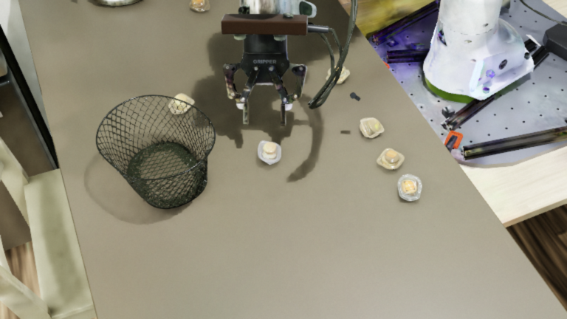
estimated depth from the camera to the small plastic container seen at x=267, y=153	120.8cm
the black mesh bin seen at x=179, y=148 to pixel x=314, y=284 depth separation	18.7cm
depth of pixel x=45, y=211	155.3cm
